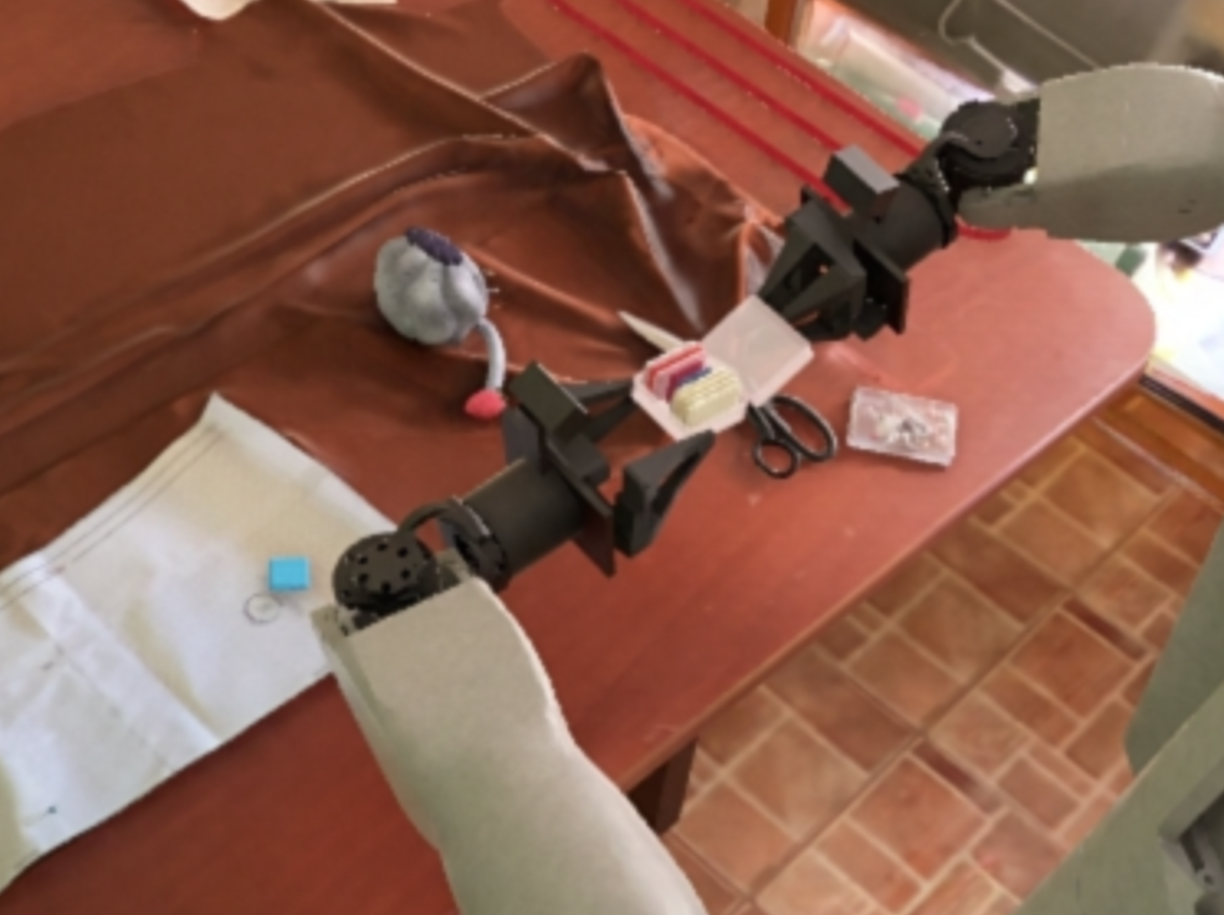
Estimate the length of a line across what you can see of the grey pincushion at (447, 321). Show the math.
Actual size ≈ 6.3 cm
Opposite edges: (423, 343), (487, 288)
Size in the image = √((487 − 423)² + (343 − 288)²) = 84 px
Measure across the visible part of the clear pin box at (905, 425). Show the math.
Actual size ≈ 7.9 cm
Opposite edges: (850, 414), (954, 435)
Size in the image = √((954 − 850)² + (435 − 414)²) = 106 px
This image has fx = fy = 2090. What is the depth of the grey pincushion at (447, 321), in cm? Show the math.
Depth = focal length × actual size ÷ size in the image = 2090 × 6.3 ÷ 84 = 156.8 cm
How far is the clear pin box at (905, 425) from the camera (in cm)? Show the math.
Depth = focal length × actual size ÷ size in the image = 2090 × 7.9 ÷ 106 = 155.8 cm
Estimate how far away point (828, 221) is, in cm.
139.4
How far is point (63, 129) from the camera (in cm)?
171.6
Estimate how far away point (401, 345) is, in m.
1.572
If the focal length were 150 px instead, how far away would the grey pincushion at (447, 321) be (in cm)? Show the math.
Depth = focal length × actual size ÷ size in the image = 150 × 6.3 ÷ 84 = 11.2 cm
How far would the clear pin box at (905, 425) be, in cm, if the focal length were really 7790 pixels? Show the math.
Depth = focal length × actual size ÷ size in the image = 7790 × 7.9 ÷ 106 = 580.6 cm
